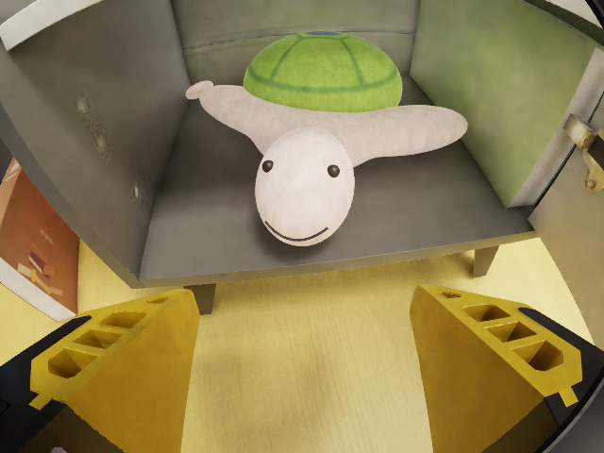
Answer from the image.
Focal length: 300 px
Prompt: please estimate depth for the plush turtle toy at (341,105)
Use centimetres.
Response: approximately 23.0 cm

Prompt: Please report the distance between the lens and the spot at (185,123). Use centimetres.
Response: approximately 33.6 cm

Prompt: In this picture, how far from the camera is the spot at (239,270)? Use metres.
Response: approximately 0.213 m

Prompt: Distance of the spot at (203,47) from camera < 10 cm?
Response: no

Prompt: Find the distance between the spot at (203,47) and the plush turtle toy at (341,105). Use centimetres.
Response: approximately 24.2 cm

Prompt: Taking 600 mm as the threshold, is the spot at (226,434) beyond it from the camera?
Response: no

